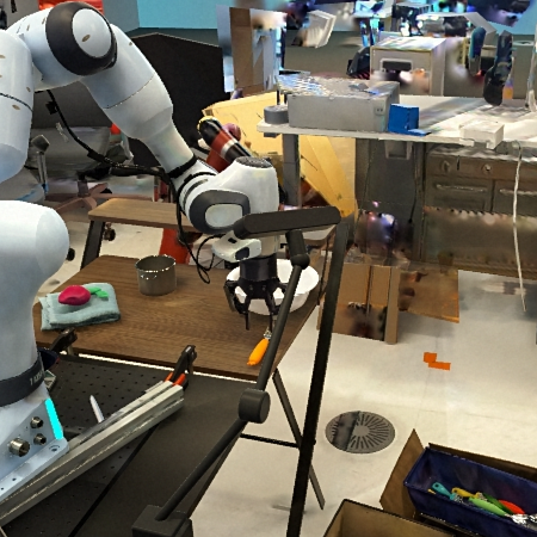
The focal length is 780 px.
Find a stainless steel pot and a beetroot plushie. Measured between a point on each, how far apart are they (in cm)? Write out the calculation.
Stainless steel pot: pixel (159, 266), depth ≈ 192.0 cm
Beetroot plushie: pixel (80, 294), depth ≈ 174.1 cm
Gap in the image plane ≈ 15.3 cm
Depth gap = 192.0 - 174.1 = 17.9 cm
Straight-line distance = sqrt(gap in the image plane^2 + depth gap^2) = sqrt(15.3^2 + 17.9^2) = 23.5 cm
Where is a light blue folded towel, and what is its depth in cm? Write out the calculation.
Position in the image: (88, 313)
Edge pixels: (41, 311), (116, 300)
Size in pixels = sqrt((116 - 41)^2 + (311 - 300)^2) = 76 px
Real size ≈ 16.7 cm
Distance = focal length * real size / size in pixels = 780 * 16.7 / 76 = 171.4 cm
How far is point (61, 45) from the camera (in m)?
1.105
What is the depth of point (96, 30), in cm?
112.3
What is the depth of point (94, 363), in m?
1.529
